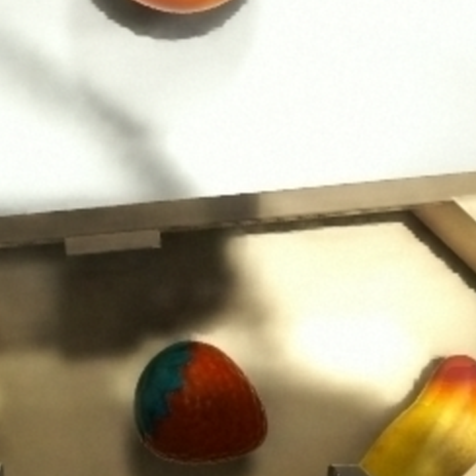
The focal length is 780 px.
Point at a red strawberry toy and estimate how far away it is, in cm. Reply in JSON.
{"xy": [203, 428], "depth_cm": 26.5}
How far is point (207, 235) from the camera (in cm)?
29.7
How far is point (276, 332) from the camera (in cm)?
30.1
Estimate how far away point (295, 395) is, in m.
0.304
